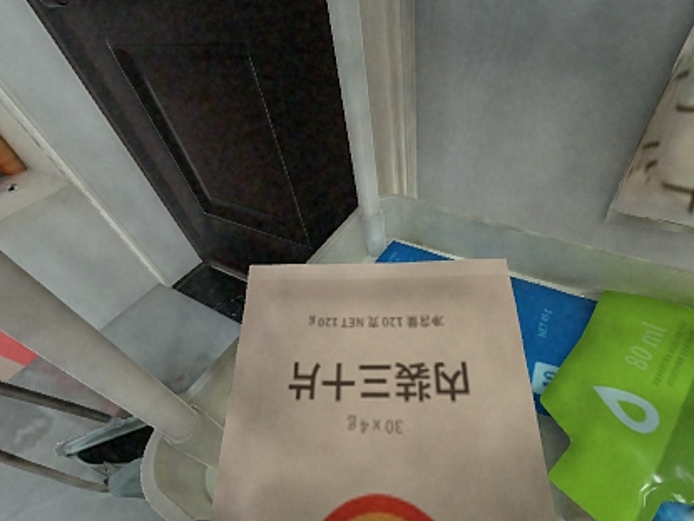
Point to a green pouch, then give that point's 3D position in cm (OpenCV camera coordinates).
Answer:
(646,394), at (14.6, 6.6, 14.8)

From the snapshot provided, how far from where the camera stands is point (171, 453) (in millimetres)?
156

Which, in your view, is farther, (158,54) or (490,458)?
(158,54)

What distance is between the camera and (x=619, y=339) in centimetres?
17.2

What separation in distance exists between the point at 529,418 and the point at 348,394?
0.155ft

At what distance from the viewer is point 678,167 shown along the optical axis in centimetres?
18.2

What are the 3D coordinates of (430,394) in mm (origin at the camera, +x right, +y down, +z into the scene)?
(22, 36, 83)

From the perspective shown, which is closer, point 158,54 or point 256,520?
point 256,520

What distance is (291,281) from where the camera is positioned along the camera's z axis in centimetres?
11.3

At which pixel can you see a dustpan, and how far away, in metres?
(124, 478), 0.672 metres

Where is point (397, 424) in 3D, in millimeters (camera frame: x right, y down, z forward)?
(13, 43, 81)

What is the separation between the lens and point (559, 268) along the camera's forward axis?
21.3 centimetres

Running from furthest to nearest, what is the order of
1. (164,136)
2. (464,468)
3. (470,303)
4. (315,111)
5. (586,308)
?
(164,136) → (315,111) → (586,308) → (470,303) → (464,468)

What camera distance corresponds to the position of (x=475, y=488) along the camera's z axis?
71 mm

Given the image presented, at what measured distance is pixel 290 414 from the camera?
8.7 cm

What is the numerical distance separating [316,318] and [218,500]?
0.176 ft

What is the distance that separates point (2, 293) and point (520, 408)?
136mm

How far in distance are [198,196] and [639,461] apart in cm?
100.9

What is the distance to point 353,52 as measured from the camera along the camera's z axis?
0.592 ft
